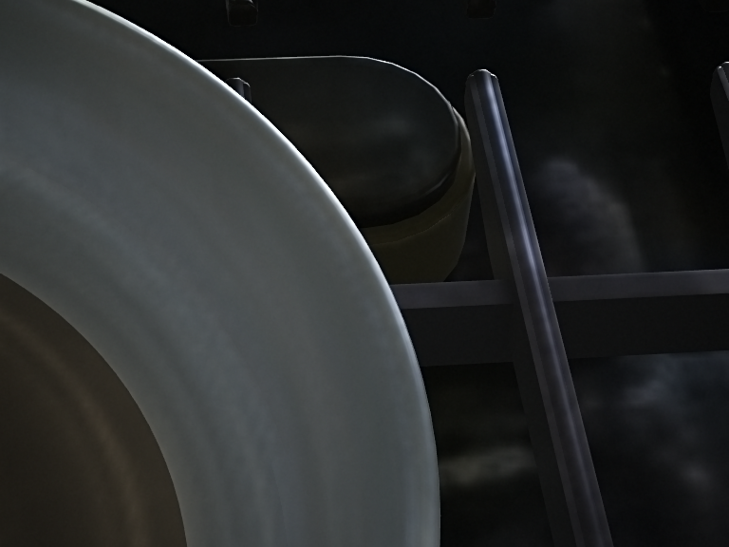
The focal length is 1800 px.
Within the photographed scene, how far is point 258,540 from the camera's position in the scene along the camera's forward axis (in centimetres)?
31.3

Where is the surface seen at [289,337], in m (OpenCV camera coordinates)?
(-0.013, 0.012, 0.326)

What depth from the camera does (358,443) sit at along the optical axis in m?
0.303

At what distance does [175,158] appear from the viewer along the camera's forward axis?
1.136 ft

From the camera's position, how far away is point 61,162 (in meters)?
0.361

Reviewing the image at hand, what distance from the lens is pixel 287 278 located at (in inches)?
12.88

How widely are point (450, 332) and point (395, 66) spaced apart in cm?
10.3

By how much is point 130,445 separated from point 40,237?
54 mm

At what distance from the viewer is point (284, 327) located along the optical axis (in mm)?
327

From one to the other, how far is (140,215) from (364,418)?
0.076 metres

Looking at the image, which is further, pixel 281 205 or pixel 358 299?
pixel 281 205

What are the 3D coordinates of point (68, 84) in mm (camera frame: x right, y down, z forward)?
(-58, -37, 357)

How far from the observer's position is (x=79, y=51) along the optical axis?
0.352 metres

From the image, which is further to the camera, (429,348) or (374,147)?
(374,147)

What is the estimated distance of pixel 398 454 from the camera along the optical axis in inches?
11.27

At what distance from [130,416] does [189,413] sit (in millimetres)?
11

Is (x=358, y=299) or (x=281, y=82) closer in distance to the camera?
(x=358, y=299)
